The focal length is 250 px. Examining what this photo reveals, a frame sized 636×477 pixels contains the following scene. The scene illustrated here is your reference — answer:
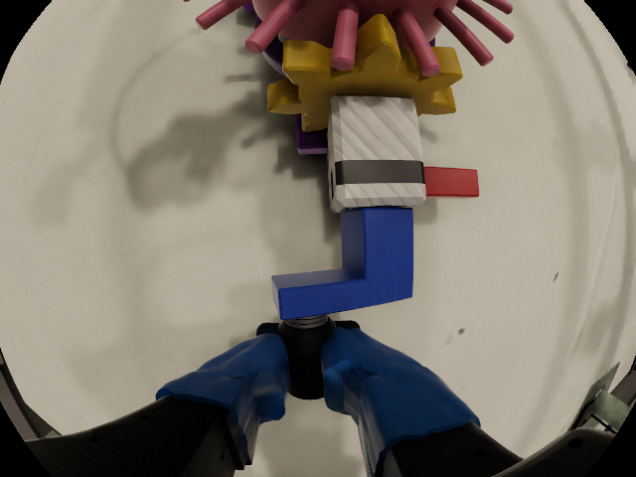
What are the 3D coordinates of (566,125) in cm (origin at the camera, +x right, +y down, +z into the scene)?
(18.3, -8.3, 10.0)

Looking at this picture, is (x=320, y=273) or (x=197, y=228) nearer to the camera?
(x=320, y=273)

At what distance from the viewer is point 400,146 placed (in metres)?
0.057

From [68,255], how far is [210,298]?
0.125 meters

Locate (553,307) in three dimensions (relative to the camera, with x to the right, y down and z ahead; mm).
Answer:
(161, 47, 109)

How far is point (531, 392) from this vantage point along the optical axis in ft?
0.375

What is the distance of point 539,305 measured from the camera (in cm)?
10.9

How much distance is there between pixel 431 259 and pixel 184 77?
16.1cm

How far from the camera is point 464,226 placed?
10.6cm

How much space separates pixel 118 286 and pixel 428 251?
17.0 centimetres

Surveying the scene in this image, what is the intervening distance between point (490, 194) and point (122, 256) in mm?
203

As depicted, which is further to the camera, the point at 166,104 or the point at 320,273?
the point at 166,104

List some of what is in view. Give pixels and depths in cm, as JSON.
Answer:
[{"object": "red rectangular bar", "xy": [467, 181], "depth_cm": 7.2}, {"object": "crank", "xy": [297, 302], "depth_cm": 5.6}]

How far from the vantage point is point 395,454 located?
0.021 m

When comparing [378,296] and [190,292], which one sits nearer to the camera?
[378,296]

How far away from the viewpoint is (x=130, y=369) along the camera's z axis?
0.114 meters

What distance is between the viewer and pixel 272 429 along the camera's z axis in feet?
0.378

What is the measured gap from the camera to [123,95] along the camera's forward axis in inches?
3.99
